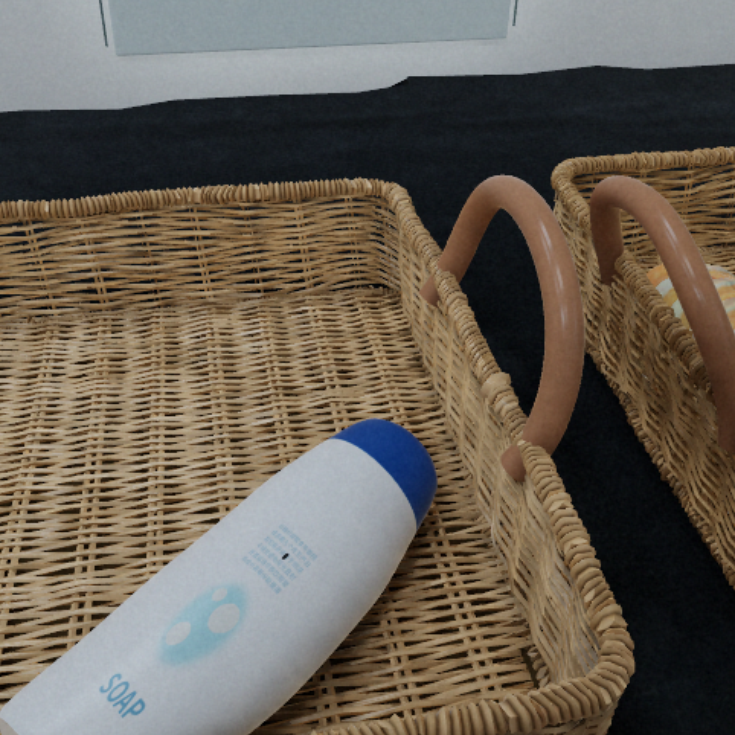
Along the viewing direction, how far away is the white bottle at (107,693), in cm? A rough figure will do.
25 cm

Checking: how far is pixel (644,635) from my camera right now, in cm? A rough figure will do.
32 cm

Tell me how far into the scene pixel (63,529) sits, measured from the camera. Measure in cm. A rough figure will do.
34 cm

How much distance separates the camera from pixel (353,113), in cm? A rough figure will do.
67 cm

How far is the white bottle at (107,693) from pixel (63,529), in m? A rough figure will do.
0.11 m

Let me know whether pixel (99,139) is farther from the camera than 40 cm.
yes

